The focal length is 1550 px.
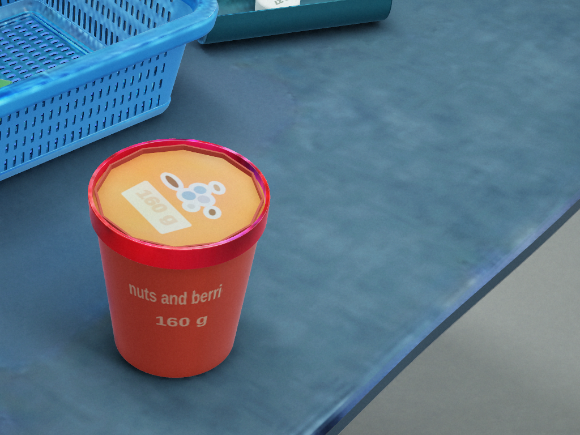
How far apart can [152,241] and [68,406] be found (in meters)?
0.134

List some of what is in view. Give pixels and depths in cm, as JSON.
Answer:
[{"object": "blue basket", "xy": [137, 61], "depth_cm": 115.9}]

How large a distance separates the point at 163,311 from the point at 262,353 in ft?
0.333

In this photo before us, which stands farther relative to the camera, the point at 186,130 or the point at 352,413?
the point at 186,130

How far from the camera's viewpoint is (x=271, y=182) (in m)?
1.208

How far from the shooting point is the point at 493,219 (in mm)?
1191

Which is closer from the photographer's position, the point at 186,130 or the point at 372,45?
the point at 186,130

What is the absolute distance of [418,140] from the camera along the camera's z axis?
4.152 feet

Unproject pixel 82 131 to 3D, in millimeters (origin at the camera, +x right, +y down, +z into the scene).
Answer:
(-161, -67, 1204)

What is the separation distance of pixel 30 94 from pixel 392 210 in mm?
290

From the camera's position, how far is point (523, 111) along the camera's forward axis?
1310 millimetres

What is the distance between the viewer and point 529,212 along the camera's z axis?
3.940ft

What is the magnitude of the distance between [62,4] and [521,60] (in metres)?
0.405

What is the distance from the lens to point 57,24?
1.352 meters

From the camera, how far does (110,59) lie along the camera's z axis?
44.81 inches

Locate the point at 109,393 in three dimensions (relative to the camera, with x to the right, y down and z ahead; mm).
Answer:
(-118, 115, 1016)

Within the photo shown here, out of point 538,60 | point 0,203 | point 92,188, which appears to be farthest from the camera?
point 538,60

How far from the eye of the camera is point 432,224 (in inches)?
46.50
